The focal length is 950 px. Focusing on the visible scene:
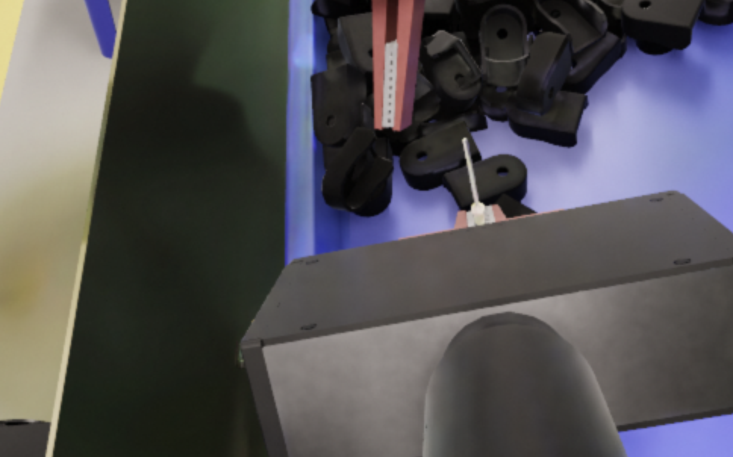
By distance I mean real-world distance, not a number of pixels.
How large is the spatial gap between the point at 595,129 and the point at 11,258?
4.030 feet

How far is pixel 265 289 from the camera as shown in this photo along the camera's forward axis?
54.2cm

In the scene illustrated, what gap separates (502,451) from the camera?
6.59 inches

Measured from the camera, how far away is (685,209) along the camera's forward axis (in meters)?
0.30

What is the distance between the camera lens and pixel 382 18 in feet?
1.48

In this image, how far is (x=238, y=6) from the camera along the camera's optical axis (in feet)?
2.22

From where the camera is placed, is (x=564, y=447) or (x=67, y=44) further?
(x=67, y=44)

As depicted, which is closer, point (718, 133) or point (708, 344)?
point (708, 344)

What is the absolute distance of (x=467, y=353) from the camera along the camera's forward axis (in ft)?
0.73

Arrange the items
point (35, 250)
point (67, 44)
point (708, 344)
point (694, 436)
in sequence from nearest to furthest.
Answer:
point (708, 344), point (694, 436), point (35, 250), point (67, 44)

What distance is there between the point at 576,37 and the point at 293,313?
34.7cm

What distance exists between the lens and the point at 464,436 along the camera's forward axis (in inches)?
7.14

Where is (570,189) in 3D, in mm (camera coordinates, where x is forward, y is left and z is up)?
(537, -115, 22)

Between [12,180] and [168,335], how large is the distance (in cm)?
122.5

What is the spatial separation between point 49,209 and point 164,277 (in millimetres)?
1124

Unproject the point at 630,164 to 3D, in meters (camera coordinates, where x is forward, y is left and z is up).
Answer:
(0.538, -0.151, 0.037)

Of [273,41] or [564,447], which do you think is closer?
[564,447]

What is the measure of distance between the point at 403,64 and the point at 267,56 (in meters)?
0.21

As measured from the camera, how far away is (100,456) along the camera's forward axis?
1.639 feet

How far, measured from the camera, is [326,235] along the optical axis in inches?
20.63

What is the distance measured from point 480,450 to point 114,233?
1.458 ft

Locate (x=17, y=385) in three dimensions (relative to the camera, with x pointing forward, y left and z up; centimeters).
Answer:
(142.3, 51.5, -23.1)

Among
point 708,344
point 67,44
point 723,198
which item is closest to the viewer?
point 708,344
